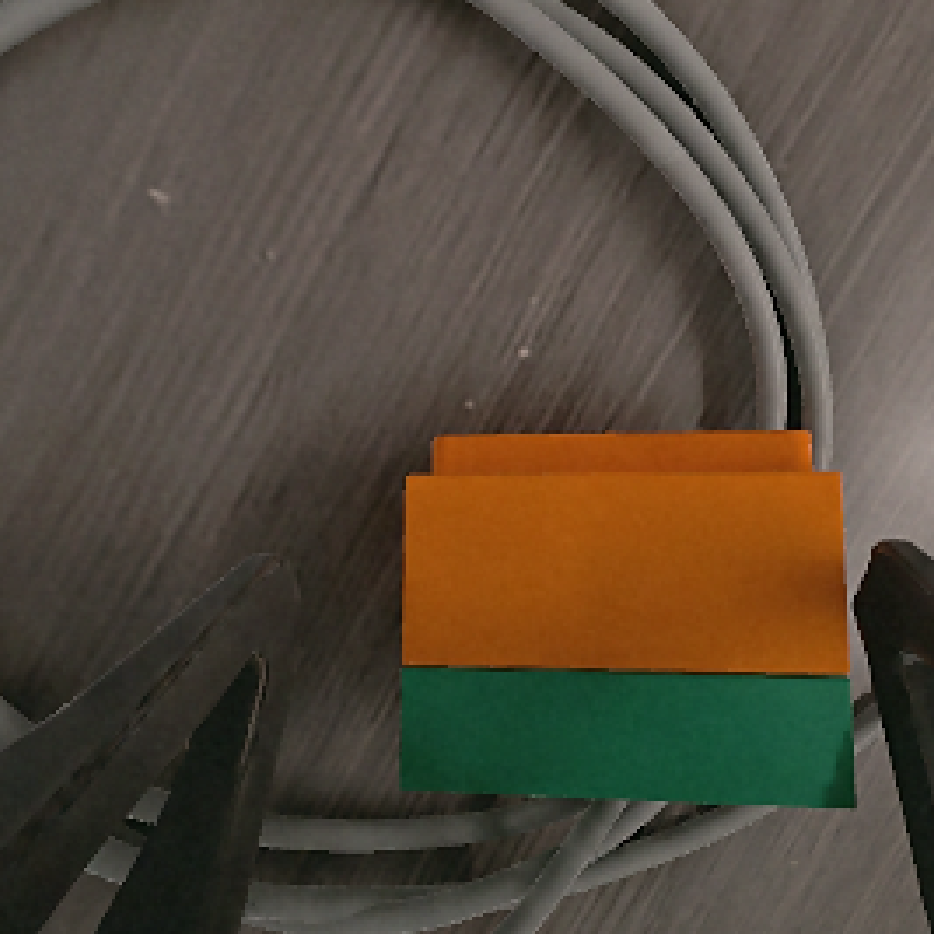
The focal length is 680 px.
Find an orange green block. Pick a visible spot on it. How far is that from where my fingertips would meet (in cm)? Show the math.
Where the fingertips would meet: pixel (575, 589), depth ≈ 10.3 cm
Orange green block: pixel (792, 739), depth ≈ 9.4 cm
Forward = object depth - fingertip depth = 9.4 - 10.3 = -0.9 cm
Right of the fingertips ≈ 3.0 cm
Down from the fingertips ≈ 1.9 cm
Distance = sqrt(forward^2 + right^2 + down^2) = sqrt((-0.9)^2 + 3.0^2 + 1.9^2) = 3.7 cm
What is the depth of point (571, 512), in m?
0.101
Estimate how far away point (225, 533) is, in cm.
13.2
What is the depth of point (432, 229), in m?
0.131
